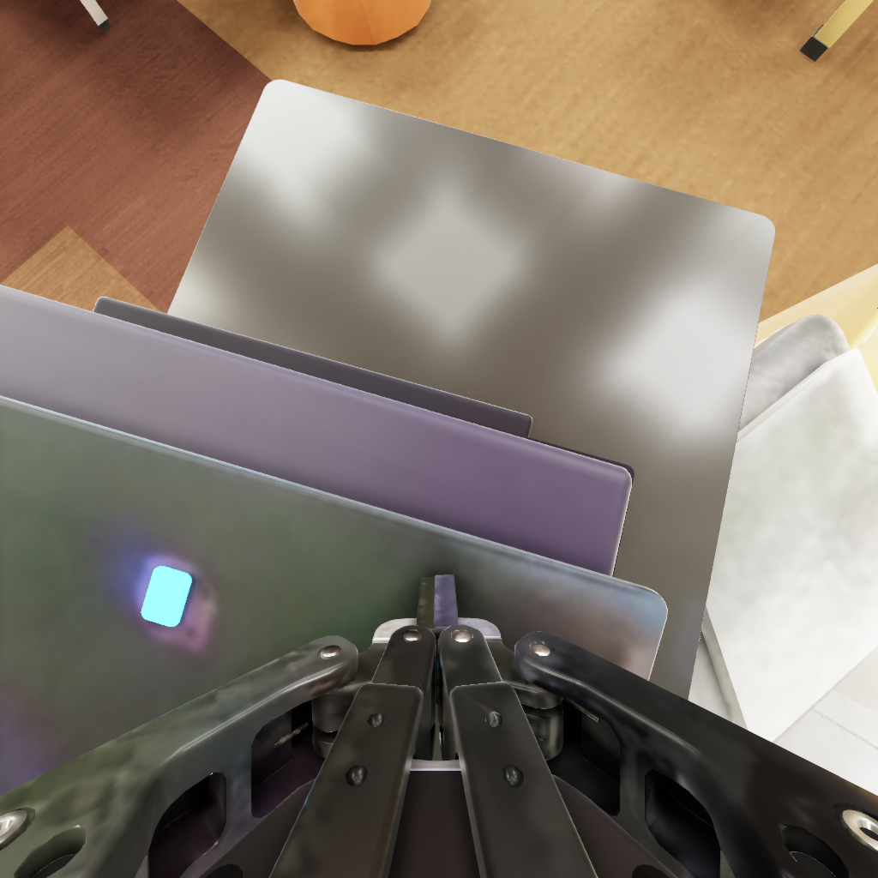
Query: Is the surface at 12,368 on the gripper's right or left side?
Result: Confirmed: left.
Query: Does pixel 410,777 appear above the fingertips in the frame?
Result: Nope.
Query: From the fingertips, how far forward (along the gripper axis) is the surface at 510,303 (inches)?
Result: The surface at 510,303: 9.3in.
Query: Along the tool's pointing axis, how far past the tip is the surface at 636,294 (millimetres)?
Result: Looks like 240mm.
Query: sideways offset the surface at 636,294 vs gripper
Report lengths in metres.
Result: I'd say 0.213m right.
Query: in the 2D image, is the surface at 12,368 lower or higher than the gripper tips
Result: In the 2D image, the surface at 12,368 appears higher than the gripper tips.
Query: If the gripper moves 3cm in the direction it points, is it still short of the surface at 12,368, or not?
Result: Yep.
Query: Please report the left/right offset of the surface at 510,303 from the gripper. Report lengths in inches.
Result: Close to 3.0in right.
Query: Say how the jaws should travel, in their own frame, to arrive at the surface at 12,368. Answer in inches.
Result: It's 8.4in left, 3.8in up and 1.7in forward.
